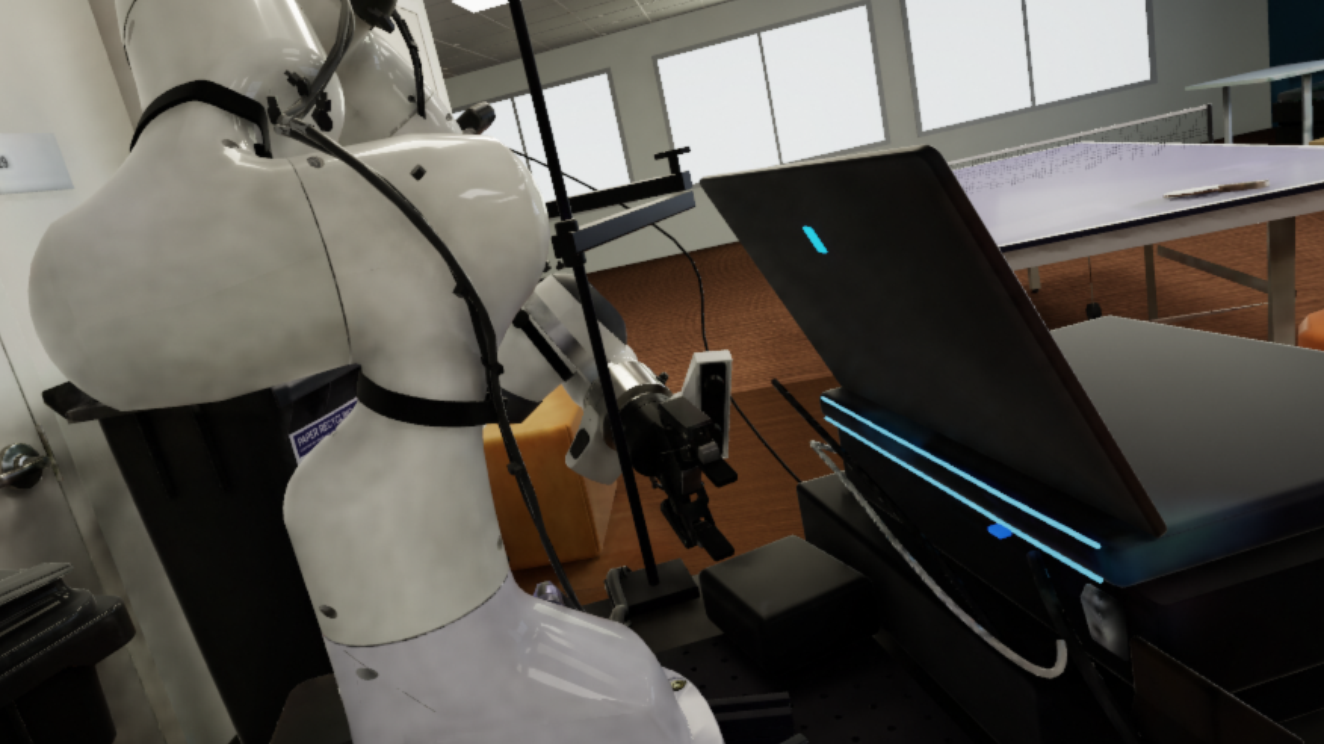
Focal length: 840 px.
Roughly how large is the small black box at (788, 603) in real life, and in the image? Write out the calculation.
Real size ≈ 12.5 cm
Opposite edges: (721, 630), (864, 575)
Size in the image = √((864 − 721)² + (630 − 575)²) = 153 px
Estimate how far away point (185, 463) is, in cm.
152.1
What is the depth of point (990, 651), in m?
0.512
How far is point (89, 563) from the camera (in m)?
1.694
